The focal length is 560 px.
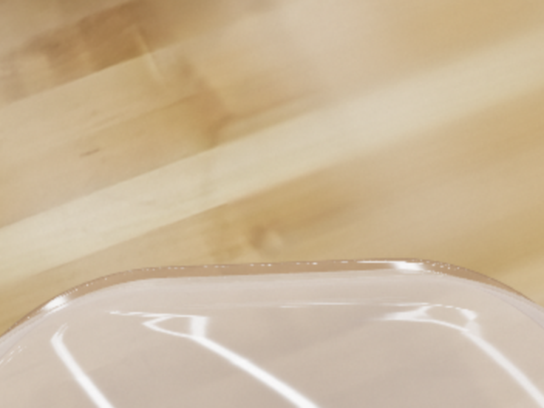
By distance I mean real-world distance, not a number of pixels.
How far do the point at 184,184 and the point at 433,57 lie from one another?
0.133 m

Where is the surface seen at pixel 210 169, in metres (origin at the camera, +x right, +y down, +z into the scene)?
(-0.029, -0.016, 0.268)

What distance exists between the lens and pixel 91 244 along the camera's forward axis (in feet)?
0.866

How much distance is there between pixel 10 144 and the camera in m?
0.265

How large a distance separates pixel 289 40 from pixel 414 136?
75mm

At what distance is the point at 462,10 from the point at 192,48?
0.130m

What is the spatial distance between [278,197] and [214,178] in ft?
0.105

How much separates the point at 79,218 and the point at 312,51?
13.6cm

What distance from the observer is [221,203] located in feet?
0.877

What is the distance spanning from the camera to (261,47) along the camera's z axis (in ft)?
0.890

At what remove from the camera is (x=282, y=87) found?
0.271 meters

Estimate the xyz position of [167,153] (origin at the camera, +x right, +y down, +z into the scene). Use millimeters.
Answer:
(-50, -23, 267)

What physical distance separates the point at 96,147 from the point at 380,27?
0.481 ft

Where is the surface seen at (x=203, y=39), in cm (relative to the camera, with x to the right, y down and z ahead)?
(-3.3, -7.7, 27.0)

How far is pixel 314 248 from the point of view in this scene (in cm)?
26.8

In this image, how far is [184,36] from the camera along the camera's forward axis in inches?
10.64

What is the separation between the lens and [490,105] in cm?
27.5

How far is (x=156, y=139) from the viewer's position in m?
0.267
